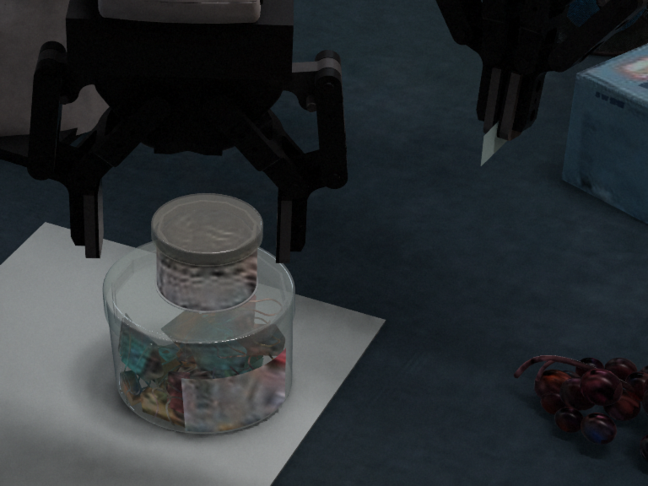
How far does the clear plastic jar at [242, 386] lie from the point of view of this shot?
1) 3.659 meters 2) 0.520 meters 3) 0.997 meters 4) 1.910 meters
3) 0.997 meters
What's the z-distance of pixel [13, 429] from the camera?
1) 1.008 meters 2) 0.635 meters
1) 1.008 meters
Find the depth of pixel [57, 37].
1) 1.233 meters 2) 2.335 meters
1) 1.233 meters
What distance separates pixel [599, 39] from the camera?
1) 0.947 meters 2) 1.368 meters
1) 0.947 meters
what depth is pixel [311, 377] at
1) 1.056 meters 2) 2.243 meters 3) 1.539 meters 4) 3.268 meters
1) 1.056 meters
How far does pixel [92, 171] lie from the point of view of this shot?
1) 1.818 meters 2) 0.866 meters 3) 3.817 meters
2) 0.866 meters
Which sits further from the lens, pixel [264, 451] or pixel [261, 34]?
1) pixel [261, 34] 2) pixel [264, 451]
2) pixel [264, 451]
